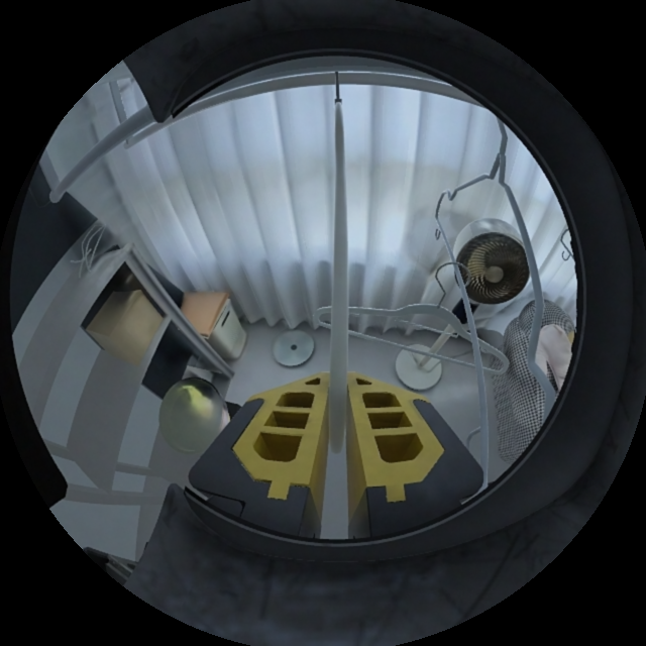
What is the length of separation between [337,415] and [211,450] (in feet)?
0.150

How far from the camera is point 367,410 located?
0.204ft

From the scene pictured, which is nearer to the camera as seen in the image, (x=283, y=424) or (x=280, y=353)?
(x=283, y=424)

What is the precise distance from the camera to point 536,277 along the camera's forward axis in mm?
87

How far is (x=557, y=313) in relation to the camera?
73.3 cm

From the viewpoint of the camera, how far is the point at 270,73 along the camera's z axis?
0.091m

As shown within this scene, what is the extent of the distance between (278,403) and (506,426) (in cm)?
147.1

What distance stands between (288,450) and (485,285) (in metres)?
0.735

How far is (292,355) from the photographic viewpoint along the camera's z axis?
1464 mm

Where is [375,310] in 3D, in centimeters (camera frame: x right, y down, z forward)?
(8.5, -2.0, 35.8)

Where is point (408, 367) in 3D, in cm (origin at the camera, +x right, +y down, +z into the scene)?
(53.4, 28.1, 134.3)

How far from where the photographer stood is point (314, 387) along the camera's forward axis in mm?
78

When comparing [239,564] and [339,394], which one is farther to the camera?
[339,394]

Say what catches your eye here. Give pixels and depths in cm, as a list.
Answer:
- round flat disc (299, 350): 148.2 cm
- white hanger (342, 256): 8.6 cm

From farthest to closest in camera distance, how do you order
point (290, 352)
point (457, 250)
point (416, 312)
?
point (290, 352), point (457, 250), point (416, 312)

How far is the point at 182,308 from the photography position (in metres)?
1.330

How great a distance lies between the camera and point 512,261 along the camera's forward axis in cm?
47.3

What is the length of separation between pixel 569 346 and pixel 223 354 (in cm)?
204.1
